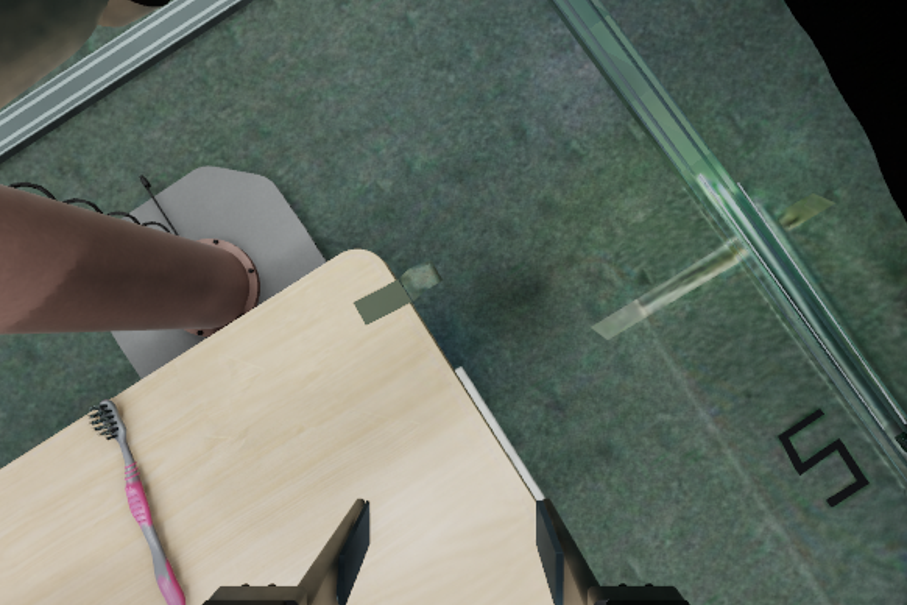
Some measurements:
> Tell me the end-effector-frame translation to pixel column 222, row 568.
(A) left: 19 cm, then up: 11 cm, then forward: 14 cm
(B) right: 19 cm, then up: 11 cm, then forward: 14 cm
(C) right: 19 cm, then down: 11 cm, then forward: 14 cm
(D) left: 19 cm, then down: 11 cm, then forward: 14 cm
D
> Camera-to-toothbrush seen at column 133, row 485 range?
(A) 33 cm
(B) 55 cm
A
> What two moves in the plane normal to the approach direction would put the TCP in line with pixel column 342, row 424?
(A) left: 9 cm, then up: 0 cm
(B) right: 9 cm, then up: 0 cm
A
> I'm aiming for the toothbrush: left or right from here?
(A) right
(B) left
B
